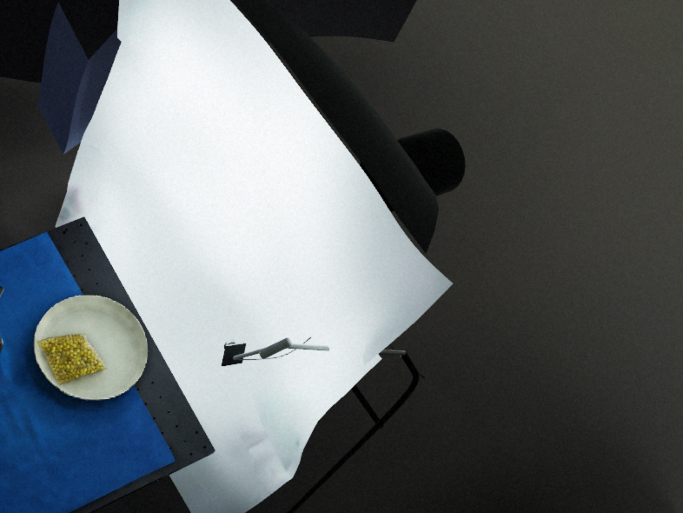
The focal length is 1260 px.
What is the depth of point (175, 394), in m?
2.24
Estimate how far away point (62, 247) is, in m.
2.28
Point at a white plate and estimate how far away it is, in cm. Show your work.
Pixel: (87, 316)
Edge pixels: (34, 347), (147, 347)
Span in the image = 147 - 34 = 113 px
True span: about 19.8 cm
Distance from the camera = focal length * true span / span in the image = 1260 * 19.8 / 113 = 220.8 cm
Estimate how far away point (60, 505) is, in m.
2.12
